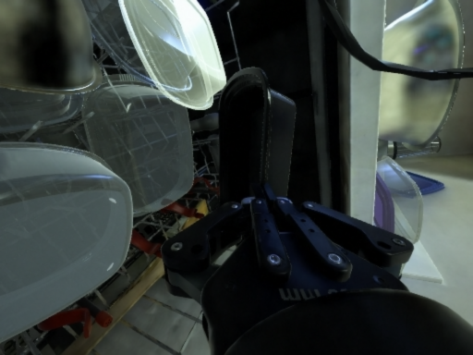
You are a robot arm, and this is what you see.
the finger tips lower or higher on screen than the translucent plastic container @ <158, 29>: lower
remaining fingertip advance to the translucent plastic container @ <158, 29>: 0.11 metres
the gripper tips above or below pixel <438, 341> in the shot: above
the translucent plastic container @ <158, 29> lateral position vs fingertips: 0.11 metres left
